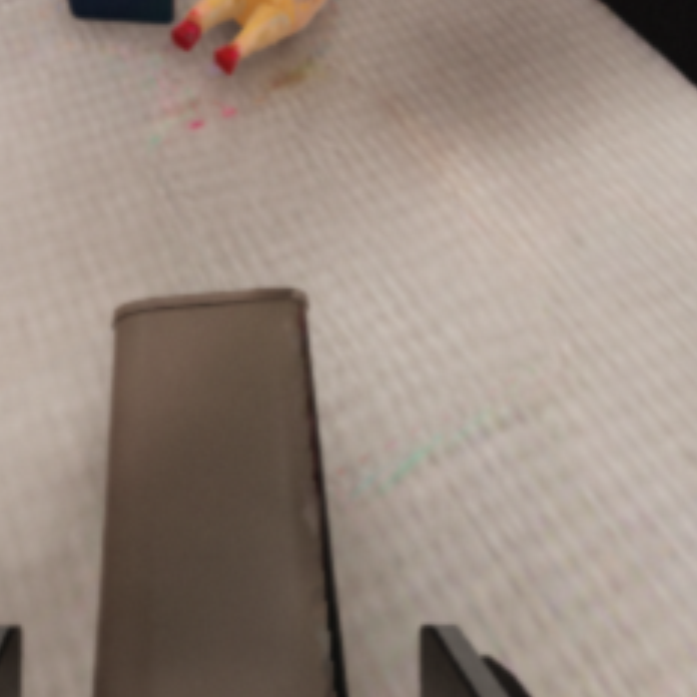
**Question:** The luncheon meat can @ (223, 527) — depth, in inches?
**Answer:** 4.5 inches.

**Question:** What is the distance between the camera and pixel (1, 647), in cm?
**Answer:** 10.1 centimetres.

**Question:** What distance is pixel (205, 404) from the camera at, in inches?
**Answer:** 4.7 inches.

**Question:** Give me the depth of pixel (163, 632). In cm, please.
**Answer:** 10.6 centimetres.

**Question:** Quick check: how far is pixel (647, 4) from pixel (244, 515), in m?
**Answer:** 0.489 metres.

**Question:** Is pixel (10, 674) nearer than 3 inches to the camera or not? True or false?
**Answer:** False.

